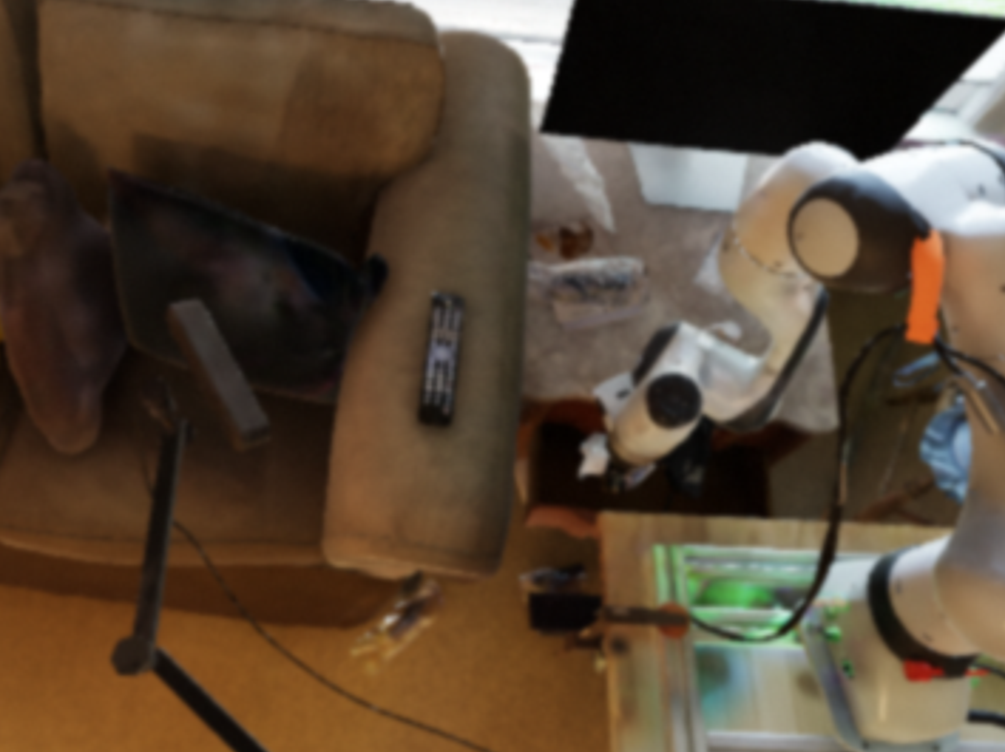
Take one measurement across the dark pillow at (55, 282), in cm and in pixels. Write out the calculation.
True span ≈ 47.9 cm
Opposite edges: (32, 159), (86, 448)
Apparent span = √((86 - 32)² + (448 - 159)²) = 294 px
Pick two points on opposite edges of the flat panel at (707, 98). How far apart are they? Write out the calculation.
True span ≈ 61.1 cm
Opposite edges: (551, 83), (922, 119)
Apparent span = √((922 - 551)² + (119 - 83)²) = 373 px
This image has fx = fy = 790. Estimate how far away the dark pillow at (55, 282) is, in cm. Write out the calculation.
Depth = focal length × true span / apparent span = 790 × 47.9 / 294 = 128.7 cm
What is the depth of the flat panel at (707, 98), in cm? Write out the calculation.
Depth = focal length × true span / apparent span = 790 × 61.1 / 373 = 129.4 cm
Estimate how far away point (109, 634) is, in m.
1.641
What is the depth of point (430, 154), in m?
1.344
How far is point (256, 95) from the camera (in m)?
1.273
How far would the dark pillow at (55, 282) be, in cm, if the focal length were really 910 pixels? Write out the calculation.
Depth = focal length × true span / apparent span = 910 × 47.9 / 294 = 148.3 cm
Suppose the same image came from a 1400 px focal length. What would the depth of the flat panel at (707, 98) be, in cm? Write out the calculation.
Depth = focal length × true span / apparent span = 1400 × 61.1 / 373 = 229.3 cm
